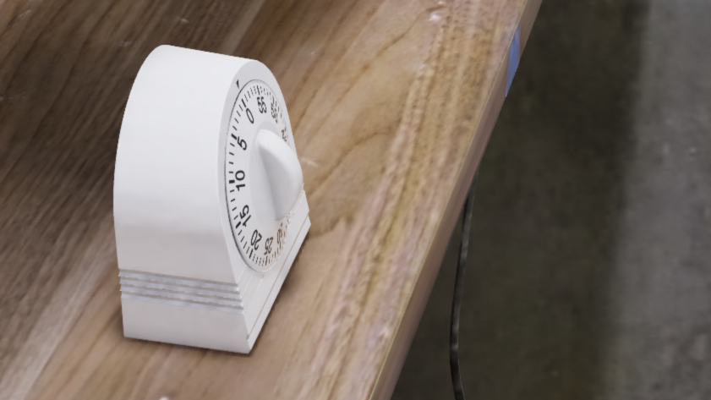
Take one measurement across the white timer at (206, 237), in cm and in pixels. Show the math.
Real size ≈ 9.9 cm
Edge pixels: (192, 346), (231, 55)
Apparent size = √((231 − 192)² + (346 − 55)²) = 294 px
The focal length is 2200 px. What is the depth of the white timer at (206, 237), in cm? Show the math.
Depth = focal length × real size / apparent size = 2200 × 9.9 / 294 = 74.1 cm
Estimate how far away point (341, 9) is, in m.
0.939
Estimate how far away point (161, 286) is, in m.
0.731
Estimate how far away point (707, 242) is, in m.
1.701
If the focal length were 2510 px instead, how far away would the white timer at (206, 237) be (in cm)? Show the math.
Depth = focal length × real size / apparent size = 2510 × 9.9 / 294 = 84.5 cm
